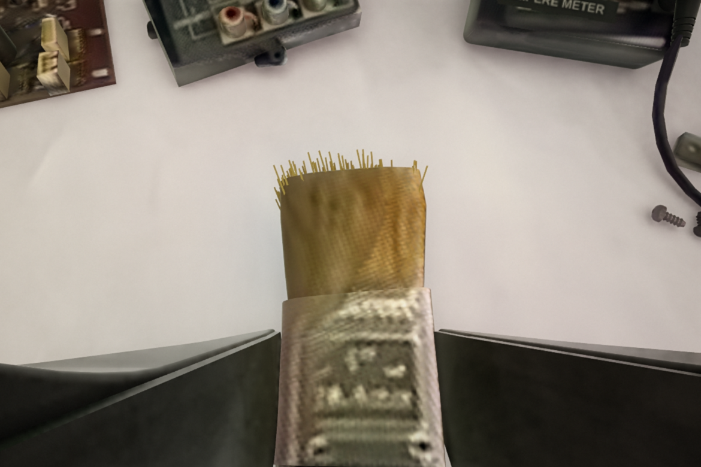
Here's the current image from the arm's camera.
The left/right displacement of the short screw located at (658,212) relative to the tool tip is 10.6 centimetres right.
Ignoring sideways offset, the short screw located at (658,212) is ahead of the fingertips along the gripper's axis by 6.6 centimetres.
